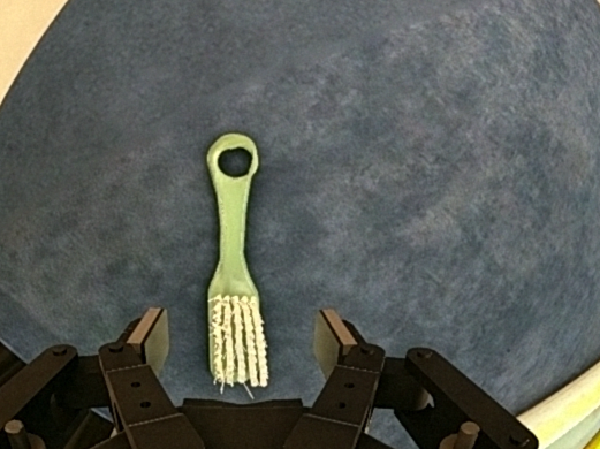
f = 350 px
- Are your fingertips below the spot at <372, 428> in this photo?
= no
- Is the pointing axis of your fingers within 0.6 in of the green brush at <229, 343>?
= no
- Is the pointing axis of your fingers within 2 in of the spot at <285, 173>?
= no
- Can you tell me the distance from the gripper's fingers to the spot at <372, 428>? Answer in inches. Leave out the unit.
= 7.1
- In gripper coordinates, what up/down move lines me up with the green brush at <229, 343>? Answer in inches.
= 1.2 down
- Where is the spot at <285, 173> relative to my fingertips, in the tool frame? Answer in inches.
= 1.1 right, 2.7 up, 2.8 forward
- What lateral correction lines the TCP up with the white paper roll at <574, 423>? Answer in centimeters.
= 34.0 right
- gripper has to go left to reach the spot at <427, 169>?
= no
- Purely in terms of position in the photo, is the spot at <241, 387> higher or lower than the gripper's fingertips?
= lower
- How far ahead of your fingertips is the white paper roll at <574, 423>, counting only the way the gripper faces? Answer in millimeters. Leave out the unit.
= 29
